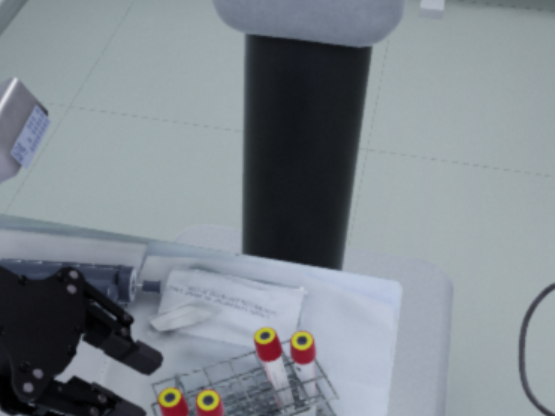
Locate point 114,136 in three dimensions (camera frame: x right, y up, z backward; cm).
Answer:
(-39.4, 17.1, -206.1)

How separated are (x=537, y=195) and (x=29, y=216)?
1.129m

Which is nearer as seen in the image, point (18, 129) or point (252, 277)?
point (18, 129)

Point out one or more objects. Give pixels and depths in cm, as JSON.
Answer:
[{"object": "torn strip", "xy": [181, 312], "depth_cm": 64.3}, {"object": "white pouch", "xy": [287, 306], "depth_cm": 65.5}]

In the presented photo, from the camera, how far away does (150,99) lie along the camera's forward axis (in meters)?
2.176

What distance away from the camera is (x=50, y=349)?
0.459 m

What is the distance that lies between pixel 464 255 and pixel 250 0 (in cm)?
115.5

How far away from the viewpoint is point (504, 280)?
1.766m

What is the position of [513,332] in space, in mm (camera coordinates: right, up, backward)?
(451, -240, -1666)

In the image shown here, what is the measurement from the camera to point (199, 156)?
2018 mm

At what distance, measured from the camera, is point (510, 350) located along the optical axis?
1.634m

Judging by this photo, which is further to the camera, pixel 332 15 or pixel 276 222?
pixel 276 222

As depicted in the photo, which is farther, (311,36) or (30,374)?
(311,36)

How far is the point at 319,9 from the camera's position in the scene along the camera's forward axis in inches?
30.20

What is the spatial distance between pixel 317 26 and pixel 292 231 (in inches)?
10.78

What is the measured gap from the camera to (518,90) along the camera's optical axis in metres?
2.255

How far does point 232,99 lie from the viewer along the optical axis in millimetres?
2187

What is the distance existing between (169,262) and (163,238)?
3.729ft
